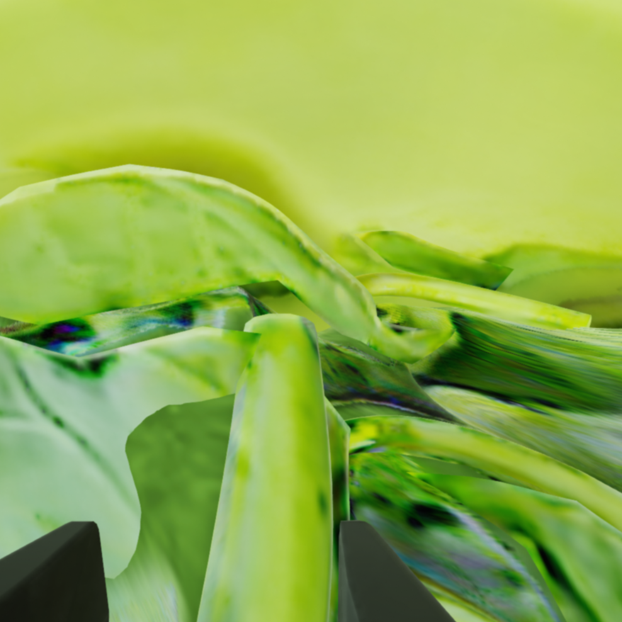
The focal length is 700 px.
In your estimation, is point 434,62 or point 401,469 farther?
point 434,62

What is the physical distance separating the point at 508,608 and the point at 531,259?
13.1 cm

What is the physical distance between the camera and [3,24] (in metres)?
0.145

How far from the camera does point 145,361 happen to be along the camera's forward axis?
11.3cm

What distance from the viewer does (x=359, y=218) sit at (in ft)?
0.740

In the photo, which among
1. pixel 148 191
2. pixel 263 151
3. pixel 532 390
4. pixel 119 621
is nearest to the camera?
pixel 119 621

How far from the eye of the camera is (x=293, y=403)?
4.08 inches

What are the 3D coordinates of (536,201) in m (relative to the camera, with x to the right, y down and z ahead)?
(0.060, -0.029, 0.188)

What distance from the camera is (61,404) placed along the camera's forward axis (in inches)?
4.48

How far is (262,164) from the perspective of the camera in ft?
0.665

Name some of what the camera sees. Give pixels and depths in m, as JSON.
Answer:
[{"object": "loose leaf", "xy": [169, 252], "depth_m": 0.127}, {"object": "green stalk", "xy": [244, 580], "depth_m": 0.084}]

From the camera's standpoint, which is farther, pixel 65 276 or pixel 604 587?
pixel 65 276

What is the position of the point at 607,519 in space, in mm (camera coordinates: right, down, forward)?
(47, 33, 112)

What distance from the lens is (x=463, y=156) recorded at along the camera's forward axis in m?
0.184

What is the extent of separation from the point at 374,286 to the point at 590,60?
0.073m

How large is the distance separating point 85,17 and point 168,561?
0.373 feet

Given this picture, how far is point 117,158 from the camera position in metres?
0.188

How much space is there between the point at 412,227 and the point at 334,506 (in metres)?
0.129
